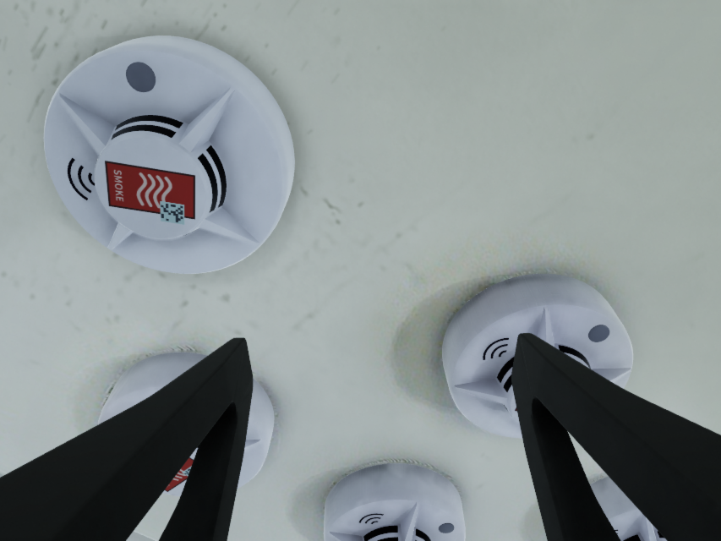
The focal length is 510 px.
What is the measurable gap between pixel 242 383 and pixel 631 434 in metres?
0.076

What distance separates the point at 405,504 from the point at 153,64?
27.6cm

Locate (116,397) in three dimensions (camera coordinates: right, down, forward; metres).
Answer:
(-0.130, 0.068, 0.272)

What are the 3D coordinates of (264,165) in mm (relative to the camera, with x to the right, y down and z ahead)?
(-38, -42, 201)

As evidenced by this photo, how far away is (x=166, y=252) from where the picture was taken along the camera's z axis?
0.221m

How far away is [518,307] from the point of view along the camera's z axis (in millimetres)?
241

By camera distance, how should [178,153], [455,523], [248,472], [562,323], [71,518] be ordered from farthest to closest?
[455,523] → [248,472] → [562,323] → [178,153] → [71,518]

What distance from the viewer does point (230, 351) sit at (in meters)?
0.104

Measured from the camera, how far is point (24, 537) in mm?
50

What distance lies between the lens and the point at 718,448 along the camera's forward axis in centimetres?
6.3

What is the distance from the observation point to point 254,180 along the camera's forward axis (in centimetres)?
20.4

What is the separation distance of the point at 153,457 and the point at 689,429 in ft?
0.238

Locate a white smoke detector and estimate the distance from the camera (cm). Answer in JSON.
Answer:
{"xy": [148, 174], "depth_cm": 18.6}

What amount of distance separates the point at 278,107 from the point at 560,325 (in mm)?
165

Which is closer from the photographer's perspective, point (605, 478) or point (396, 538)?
point (396, 538)

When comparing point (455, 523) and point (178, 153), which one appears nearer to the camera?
point (178, 153)

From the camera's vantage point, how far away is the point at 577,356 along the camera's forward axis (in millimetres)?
246

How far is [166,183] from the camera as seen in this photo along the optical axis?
0.617 ft
